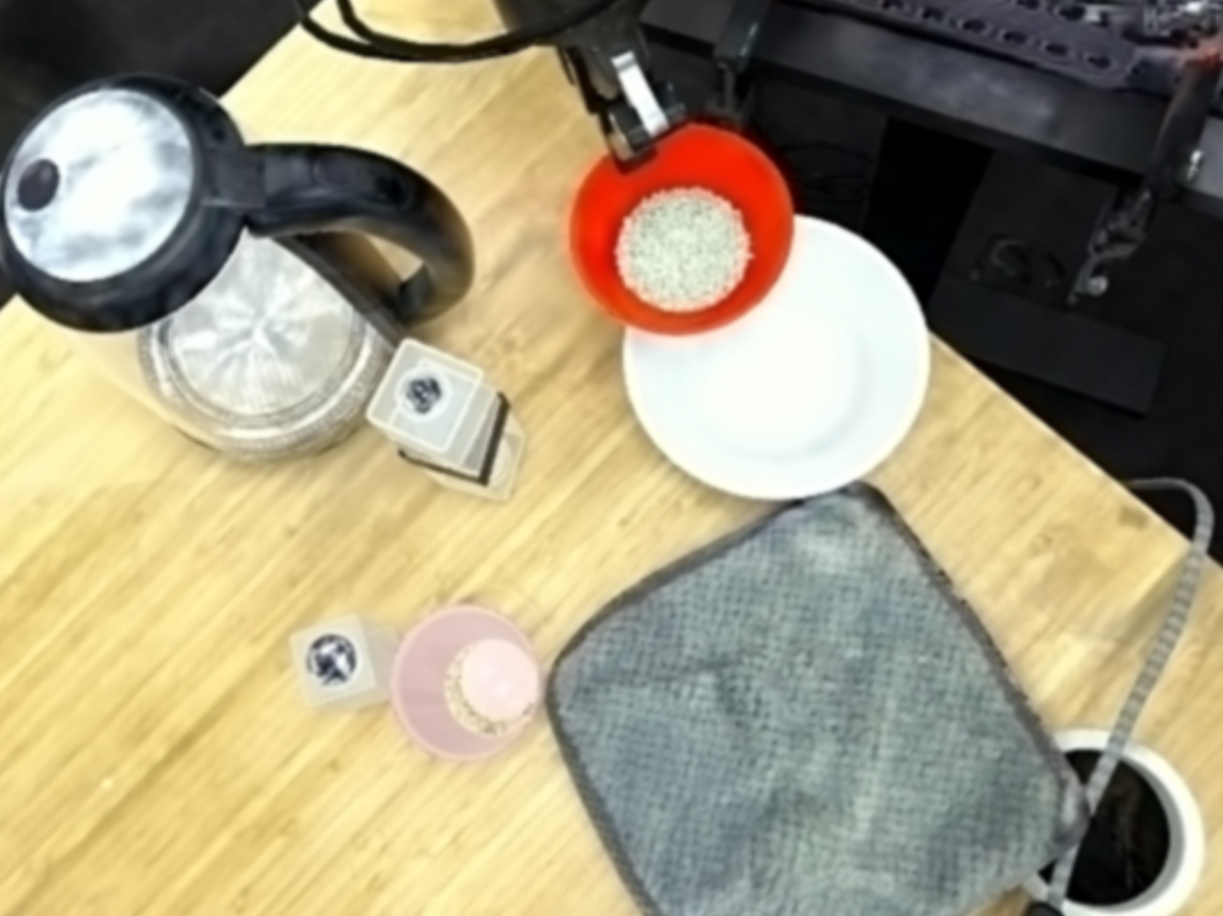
How far is the clear grinder at 460,407 from me, looking through this camera? [millimetres]
=> 602
Ignore everything else; how wide is the rice? [millimetres]
=> 67
How far is the glass kettle from me, looking through this camera? [millimetres]
=> 579
What's the minimum gripper opening that fits around the pink cup at 455,672? [millimetres]
=> 77
distance from camera to the grey cloth? [millimetres]
=> 644
